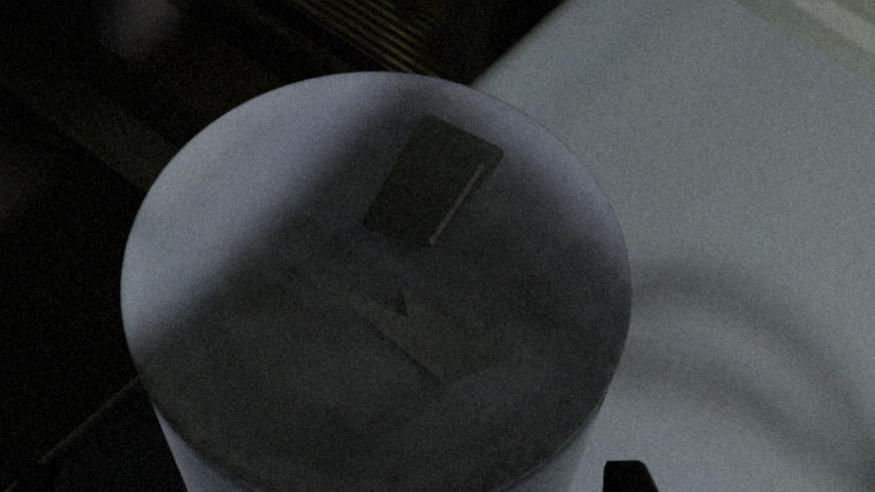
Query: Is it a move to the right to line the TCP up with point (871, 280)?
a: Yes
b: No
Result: a
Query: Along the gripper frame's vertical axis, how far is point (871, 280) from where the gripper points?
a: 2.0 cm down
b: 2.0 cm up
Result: a
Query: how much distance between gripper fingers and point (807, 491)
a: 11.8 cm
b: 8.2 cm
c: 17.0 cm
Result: c
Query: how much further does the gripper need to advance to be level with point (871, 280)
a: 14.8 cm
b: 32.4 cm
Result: a
